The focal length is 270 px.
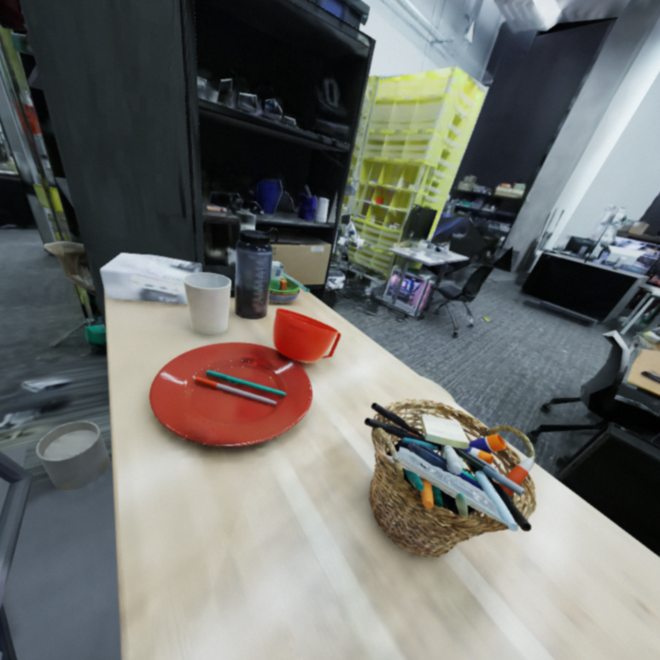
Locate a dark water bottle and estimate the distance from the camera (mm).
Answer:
(254, 274), 674 mm

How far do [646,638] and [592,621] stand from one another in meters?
0.055

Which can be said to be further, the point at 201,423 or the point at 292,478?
the point at 201,423

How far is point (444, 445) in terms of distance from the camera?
1.112ft

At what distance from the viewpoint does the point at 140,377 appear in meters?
0.456

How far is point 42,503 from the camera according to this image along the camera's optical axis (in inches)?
38.18

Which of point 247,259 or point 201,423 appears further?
point 247,259

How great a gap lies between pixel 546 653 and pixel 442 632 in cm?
10.3

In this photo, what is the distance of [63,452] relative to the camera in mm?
1028

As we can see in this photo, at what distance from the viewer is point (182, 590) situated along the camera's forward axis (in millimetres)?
230

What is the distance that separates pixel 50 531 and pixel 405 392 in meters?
1.398

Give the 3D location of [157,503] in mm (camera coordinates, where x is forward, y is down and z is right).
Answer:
(290, 204, -203)

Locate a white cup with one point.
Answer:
(214, 289)

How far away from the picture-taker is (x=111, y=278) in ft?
2.117

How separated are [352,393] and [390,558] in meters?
0.282

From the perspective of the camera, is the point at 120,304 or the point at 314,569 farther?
the point at 120,304

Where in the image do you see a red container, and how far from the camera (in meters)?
(312, 341), 0.527 meters

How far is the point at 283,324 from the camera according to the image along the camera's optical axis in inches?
20.87

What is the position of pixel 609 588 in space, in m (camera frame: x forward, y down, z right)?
(0.323, 0.313, 0.330)

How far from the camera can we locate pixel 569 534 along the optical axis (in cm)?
37.6
